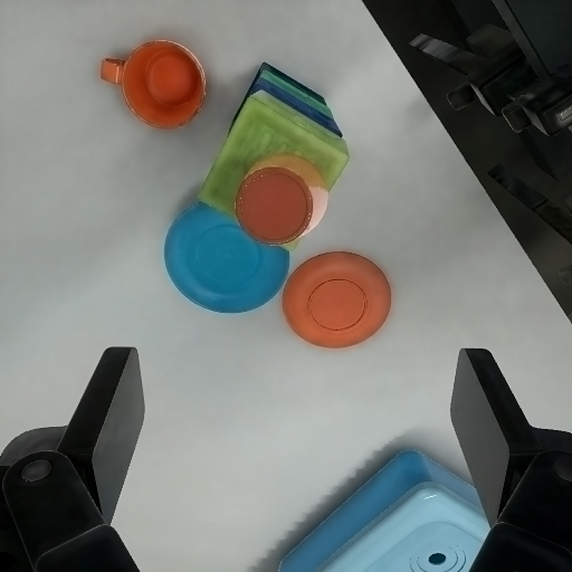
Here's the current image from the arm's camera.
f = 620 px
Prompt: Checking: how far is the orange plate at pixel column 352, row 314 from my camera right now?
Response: Around 0.552 m.

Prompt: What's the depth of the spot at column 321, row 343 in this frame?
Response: Around 0.568 m.

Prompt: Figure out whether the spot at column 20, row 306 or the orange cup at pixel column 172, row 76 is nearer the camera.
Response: The orange cup at pixel column 172, row 76.

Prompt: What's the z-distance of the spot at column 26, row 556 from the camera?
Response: Around 0.107 m.

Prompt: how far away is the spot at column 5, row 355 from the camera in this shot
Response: Around 0.576 m.

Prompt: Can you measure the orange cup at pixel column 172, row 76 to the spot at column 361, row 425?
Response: Around 0.370 m.

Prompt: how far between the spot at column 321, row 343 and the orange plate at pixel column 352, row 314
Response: Around 0.042 m.

